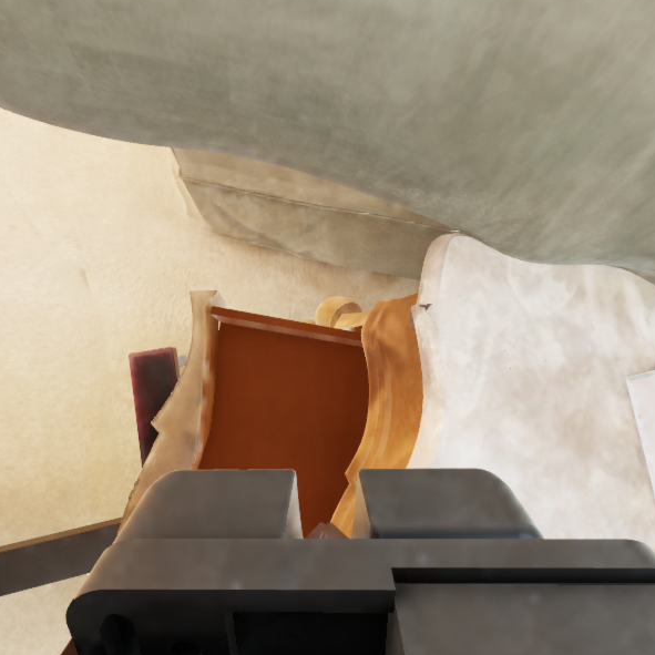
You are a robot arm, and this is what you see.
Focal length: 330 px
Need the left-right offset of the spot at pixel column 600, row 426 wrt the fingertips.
Roughly 163 mm to the right.
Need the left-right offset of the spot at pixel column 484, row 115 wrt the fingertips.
Roughly 58 mm to the right.
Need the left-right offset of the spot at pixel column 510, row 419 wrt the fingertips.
Roughly 104 mm to the right.
